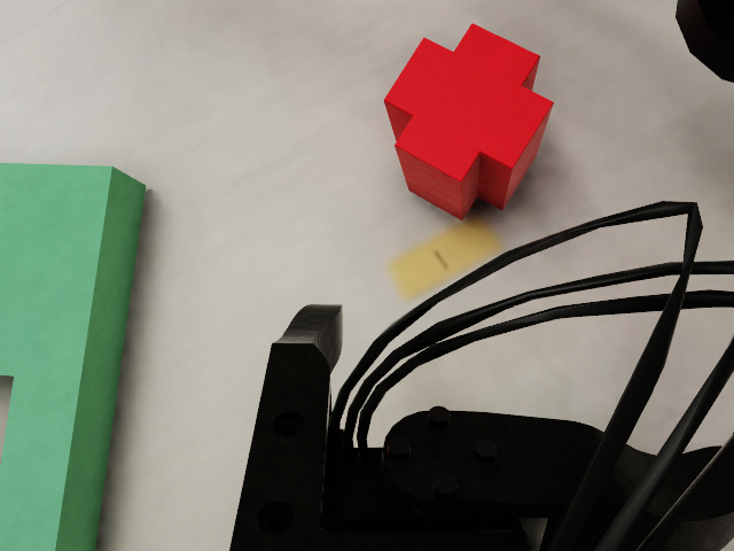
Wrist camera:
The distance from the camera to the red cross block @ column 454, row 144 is 15.3cm.
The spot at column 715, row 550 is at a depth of 9.4cm.
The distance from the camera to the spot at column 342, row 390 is 7.7cm.
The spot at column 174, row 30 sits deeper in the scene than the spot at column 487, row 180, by 5.2cm.
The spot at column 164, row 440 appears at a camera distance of 19.8cm.
